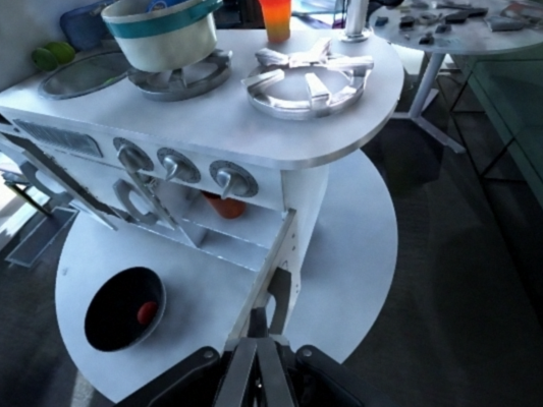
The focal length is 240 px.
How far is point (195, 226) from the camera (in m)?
0.55
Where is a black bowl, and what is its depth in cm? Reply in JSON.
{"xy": [107, 318], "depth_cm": 55.0}
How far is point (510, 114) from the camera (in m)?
1.34
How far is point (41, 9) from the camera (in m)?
0.41
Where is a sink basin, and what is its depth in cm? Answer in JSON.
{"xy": [92, 70], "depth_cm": 44.3}
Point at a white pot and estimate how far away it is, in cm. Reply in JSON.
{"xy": [138, 32], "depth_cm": 24.6}
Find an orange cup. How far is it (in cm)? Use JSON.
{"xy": [281, 22], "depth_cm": 34.7}
